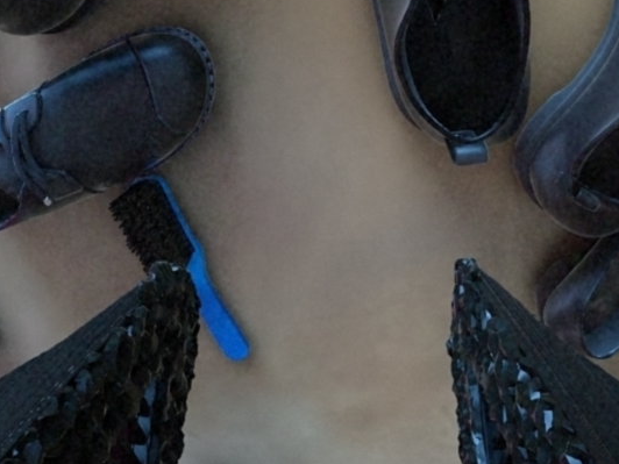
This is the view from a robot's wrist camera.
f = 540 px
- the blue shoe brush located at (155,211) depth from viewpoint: 37.2 centimetres
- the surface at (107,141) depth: 32.5 centimetres
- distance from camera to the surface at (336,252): 41.2 centimetres
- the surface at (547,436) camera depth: 5.0 centimetres
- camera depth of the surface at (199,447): 53.7 centimetres
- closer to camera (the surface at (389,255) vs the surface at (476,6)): the surface at (476,6)
